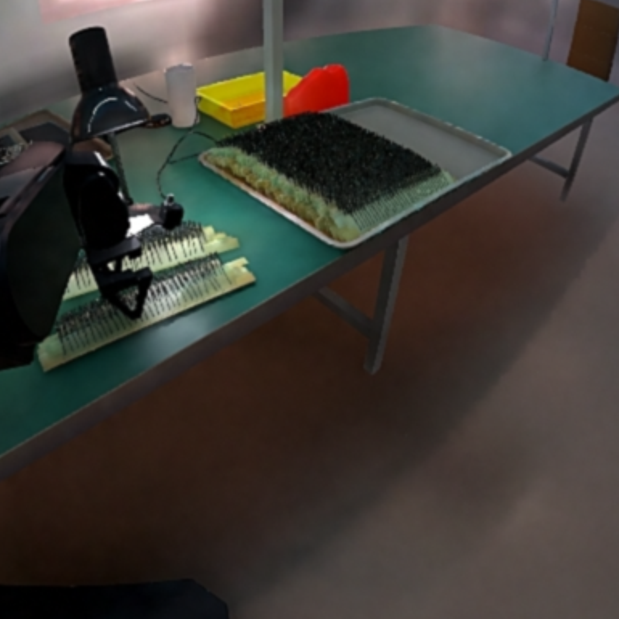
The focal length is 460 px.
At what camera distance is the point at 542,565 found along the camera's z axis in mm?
1012

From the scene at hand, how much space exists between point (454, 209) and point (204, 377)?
1484 mm

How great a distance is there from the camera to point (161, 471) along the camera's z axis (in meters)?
1.196

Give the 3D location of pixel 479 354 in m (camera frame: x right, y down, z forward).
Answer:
(0.598, 0.159, 1.542)

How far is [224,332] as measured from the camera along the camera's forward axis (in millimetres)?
605

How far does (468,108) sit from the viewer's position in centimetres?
124.9

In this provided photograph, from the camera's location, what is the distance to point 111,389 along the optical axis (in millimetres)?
518

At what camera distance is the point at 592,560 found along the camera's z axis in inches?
39.51

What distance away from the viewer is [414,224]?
2.672 feet

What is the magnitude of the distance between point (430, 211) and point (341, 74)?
52.9 cm

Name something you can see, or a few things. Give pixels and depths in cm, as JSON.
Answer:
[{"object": "white cup", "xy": [185, 87], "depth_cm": 99.6}, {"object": "shallow tray", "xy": [470, 161], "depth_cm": 97.2}, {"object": "desk lamp", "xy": [103, 87], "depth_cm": 49.7}, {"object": "pale green strip", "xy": [227, 283], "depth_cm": 64.7}]

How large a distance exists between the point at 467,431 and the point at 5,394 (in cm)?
122.9

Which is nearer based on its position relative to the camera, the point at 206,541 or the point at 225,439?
the point at 206,541

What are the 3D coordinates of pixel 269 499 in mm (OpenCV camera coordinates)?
(-102, 508, 1162)

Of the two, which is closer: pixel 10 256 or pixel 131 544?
pixel 10 256

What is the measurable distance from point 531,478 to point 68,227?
134.6 centimetres

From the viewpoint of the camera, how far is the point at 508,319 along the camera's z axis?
1.668 m

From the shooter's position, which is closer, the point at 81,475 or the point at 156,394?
the point at 81,475
